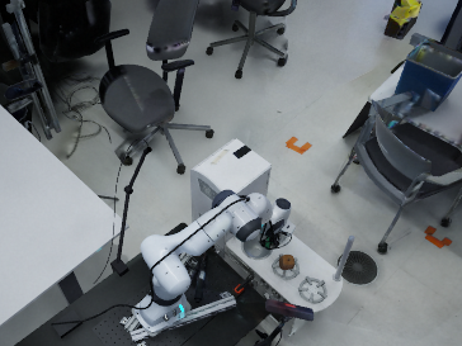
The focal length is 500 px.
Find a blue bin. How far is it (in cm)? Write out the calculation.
Pixel: (437, 61)
Edges: (406, 61), (454, 86)
Size in pixels = sqrt((454 - 406)^2 + (86 - 61)^2) = 54 px
Physical size ≈ 28.3 cm
Distance from the camera = focal length * physical size / size in pixels = 500 * 28.3 / 54 = 262.0 cm
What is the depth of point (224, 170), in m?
2.448
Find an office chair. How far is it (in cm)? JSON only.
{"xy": [237, 72], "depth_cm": 401.3}
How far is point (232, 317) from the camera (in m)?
2.140
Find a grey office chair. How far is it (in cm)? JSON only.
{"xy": [154, 99], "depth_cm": 323.3}
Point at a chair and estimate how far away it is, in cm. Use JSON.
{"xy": [410, 176], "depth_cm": 267.0}
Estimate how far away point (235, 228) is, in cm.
185.2
